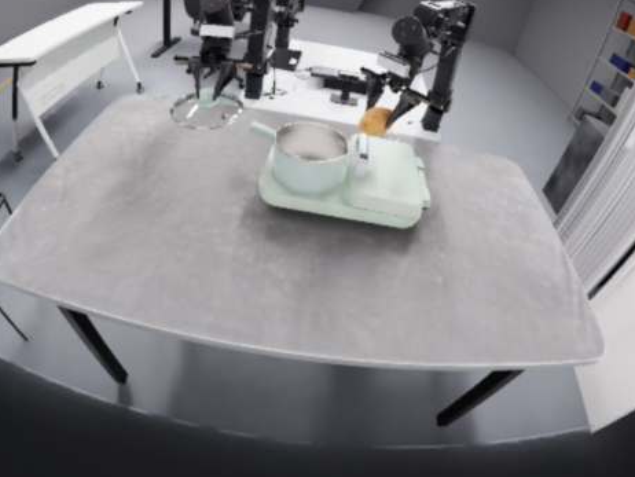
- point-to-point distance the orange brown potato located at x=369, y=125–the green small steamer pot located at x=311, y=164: 14 centimeters
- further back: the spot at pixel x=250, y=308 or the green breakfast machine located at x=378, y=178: The green breakfast machine located at x=378, y=178
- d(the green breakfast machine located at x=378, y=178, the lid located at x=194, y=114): 41 centimeters
